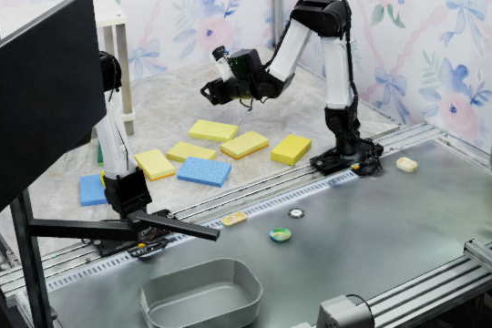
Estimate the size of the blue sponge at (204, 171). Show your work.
True size ≈ 12.4 cm
Endpoints: (181, 167), (227, 176)
Size in pixels = sqrt((227 - 181)^2 + (176 - 167)^2) = 47 px
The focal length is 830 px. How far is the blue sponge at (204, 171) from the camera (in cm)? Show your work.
Depth = focal length * true size / size in pixels = 830 * 12.4 / 47 = 219.0 cm
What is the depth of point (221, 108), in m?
2.430
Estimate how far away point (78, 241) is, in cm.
187.8
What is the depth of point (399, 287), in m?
1.718
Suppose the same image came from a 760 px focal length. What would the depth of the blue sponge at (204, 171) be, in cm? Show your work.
Depth = focal length * true size / size in pixels = 760 * 12.4 / 47 = 200.5 cm
